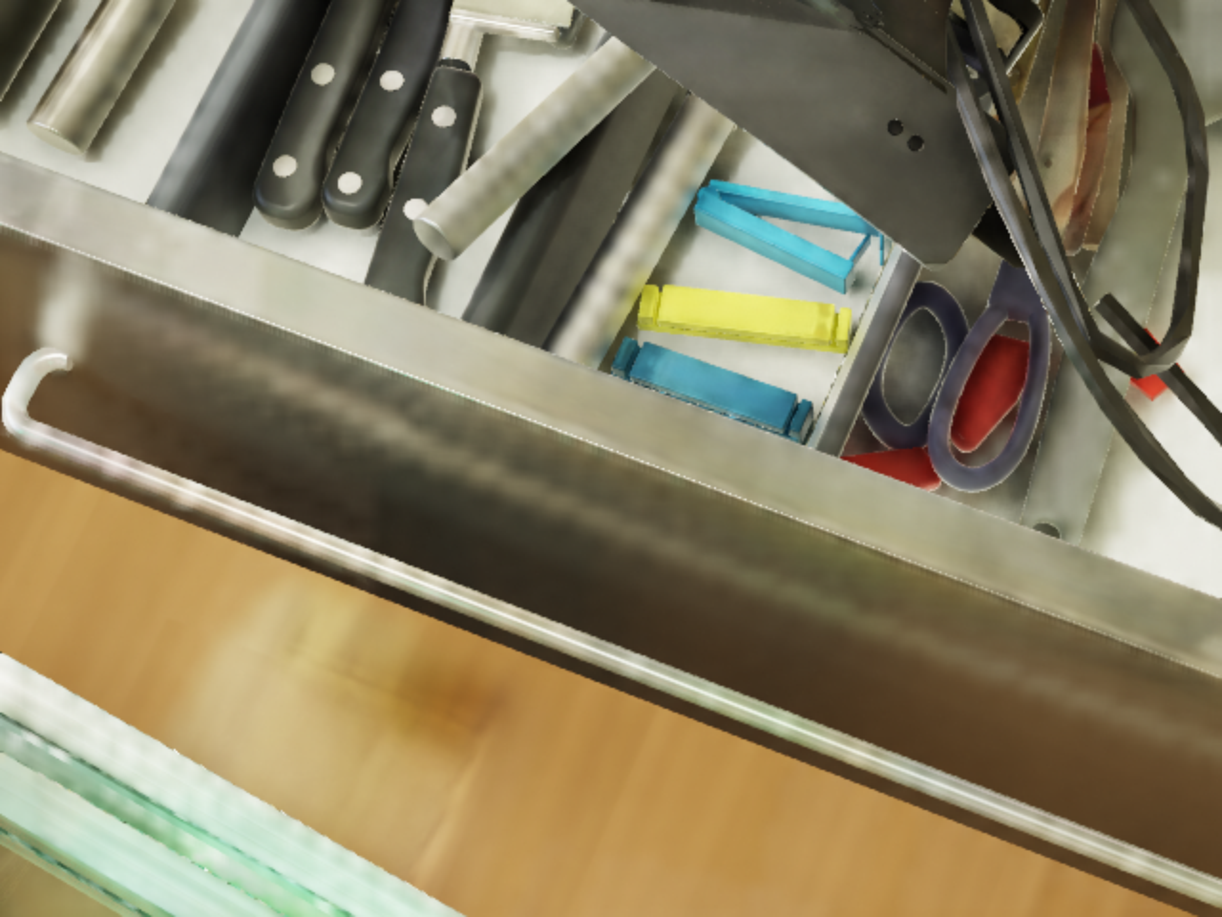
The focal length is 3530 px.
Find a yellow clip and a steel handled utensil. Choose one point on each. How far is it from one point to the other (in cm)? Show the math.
Yellow clip: pixel (732, 314), depth ~ 107.1 cm
Steel handled utensil: pixel (79, 73), depth ~ 111.4 cm
Offset in the image plane ~ 21.9 cm
Depth offset = 111.4 - 107.1 = 4.3 cm
Straight-line distance = sqrt(offset in the image plane**2 + depth offset**2) = sqrt(21.9**2 + 4.3**2) = 22.3 cm
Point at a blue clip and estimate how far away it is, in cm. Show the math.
Pixel: (726, 220)
Opposite edges: (708, 185), (860, 257)
Apparent size = sqrt((860 - 708)**2 + (257 - 185)**2) = 168 px
Physical size ~ 5.3 cm
Distance = focal length * physical size / apparent size = 3530 * 5.3 / 168 = 111.4 cm
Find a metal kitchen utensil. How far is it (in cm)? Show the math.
Pixel: (684, 163)
Opposite edges: (615, 219), (664, 248)
Apparent size = sqrt((664 - 615)**2 + (248 - 219)**2) = 57 px
Physical size ~ 1.7 cm
Distance = focal length * physical size / apparent size = 3530 * 1.7 / 57 = 105.3 cm
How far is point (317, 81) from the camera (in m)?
1.11
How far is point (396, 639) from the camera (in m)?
1.82
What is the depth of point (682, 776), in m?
1.77
